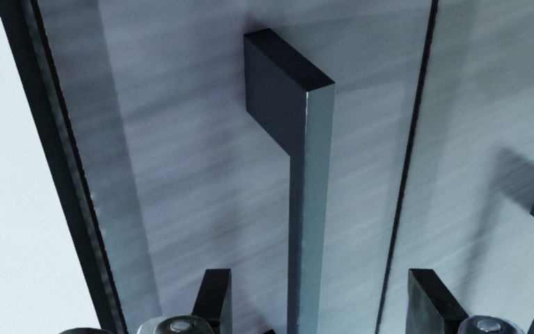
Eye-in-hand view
Query: Sideways and up-down adjustment to point the claw at pixel (371, 90)?
Result: right by 1.2 in, up by 2.1 in
Query: How far must I translate sideways so my jaws align with pixel (390, 194)?
Result: right by 2.0 in
Query: Need to align with pixel (12, 149): what's my horizontal and vertical correction?
Result: left by 3.5 in, up by 1.6 in
Query: How far to go forward till I'm level with pixel (12, 149)?
Result: 0.4 in
